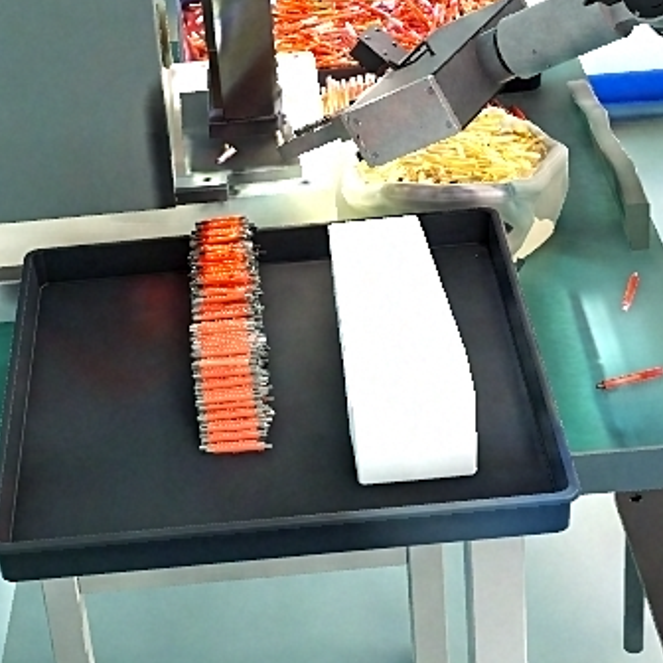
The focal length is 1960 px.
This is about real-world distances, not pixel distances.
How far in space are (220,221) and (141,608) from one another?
3.366 ft

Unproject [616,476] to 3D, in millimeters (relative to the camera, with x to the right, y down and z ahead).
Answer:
(182, 92, 1268)

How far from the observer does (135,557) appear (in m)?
1.124

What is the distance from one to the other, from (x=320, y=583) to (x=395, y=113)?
114.7 cm

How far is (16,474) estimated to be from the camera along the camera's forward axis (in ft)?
3.982

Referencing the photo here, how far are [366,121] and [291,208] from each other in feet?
0.496

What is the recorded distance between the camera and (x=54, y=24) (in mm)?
1339

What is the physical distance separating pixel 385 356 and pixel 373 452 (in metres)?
0.064

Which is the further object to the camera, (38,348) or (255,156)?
(255,156)

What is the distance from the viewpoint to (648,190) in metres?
3.131

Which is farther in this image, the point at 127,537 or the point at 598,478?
the point at 598,478

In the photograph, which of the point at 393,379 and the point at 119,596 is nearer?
the point at 393,379

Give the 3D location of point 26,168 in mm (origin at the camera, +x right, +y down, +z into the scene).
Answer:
(-218, -116, 1394)

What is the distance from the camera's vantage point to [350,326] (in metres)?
1.230

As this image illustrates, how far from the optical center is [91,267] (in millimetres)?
1411

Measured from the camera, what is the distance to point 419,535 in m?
1.129

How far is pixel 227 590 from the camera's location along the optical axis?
7.692ft
